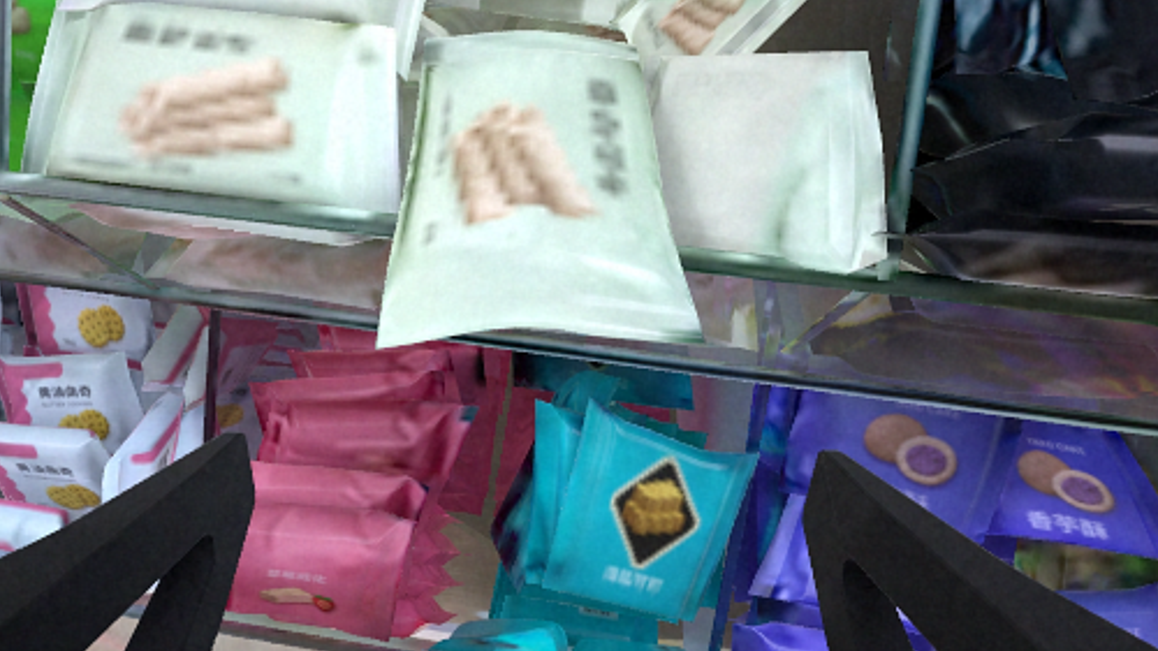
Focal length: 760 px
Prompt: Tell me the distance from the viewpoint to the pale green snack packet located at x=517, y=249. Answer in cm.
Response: About 14.7 cm.

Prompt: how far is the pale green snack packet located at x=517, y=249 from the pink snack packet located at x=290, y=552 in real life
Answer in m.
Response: About 0.188 m.

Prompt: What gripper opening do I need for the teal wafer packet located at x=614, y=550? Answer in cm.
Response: The teal wafer packet located at x=614, y=550: about 5.9 cm.

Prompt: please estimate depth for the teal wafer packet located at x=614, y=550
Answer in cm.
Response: That's 26.0 cm.

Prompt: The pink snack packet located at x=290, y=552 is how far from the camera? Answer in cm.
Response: I'd estimate 27.5 cm.

